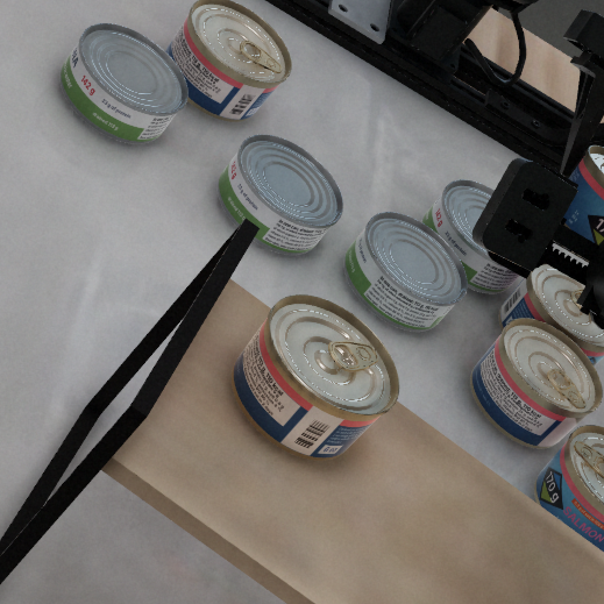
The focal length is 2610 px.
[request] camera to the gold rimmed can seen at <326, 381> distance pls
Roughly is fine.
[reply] 1.4 m
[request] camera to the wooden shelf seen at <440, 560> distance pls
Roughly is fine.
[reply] 1.4 m
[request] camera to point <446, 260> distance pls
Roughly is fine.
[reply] 1.9 m
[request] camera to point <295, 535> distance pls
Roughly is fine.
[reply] 1.4 m
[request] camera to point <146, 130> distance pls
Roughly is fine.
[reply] 1.8 m
